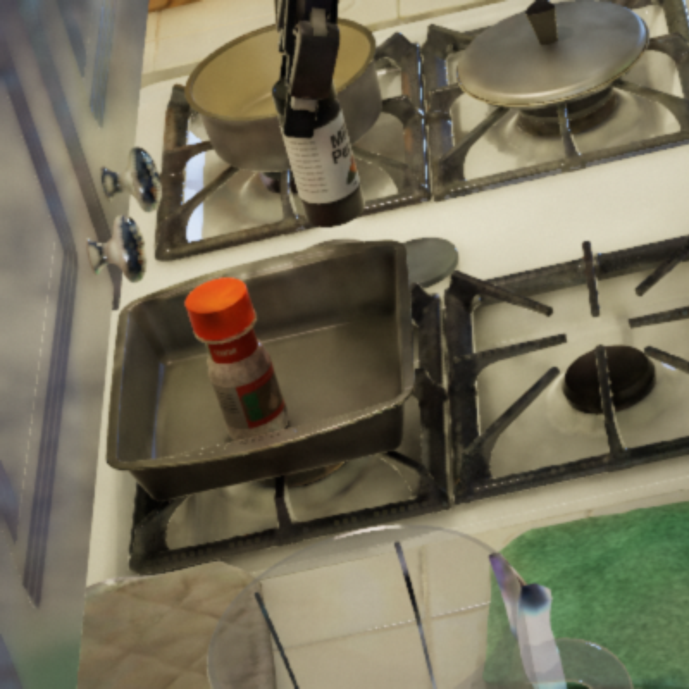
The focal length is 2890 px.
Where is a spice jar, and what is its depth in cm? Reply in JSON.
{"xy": [248, 414], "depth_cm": 200.3}
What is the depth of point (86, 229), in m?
1.30
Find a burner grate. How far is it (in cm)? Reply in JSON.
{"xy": [465, 295], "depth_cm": 214.6}
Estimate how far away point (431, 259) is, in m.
2.21
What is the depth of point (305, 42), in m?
1.94
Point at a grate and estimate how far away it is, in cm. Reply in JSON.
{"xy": [180, 212], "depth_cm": 231.7}
